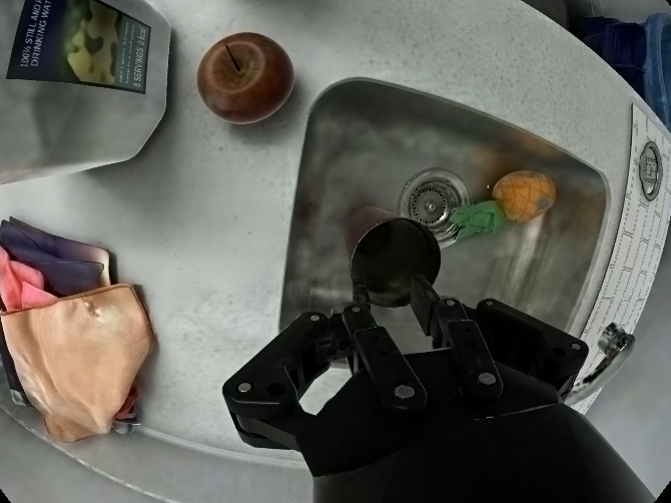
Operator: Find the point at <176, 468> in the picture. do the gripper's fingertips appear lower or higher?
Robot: higher
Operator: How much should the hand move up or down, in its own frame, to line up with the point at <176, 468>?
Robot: 29.0 cm down
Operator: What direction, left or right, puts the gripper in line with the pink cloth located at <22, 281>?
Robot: left
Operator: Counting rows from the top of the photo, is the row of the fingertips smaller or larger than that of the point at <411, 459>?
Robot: smaller
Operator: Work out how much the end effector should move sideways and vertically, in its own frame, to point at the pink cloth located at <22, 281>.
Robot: 40.6 cm to the left, then 2.2 cm down
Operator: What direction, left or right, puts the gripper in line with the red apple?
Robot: left
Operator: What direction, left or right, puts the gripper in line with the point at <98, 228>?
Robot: left
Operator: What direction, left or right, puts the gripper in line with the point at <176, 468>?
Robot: left
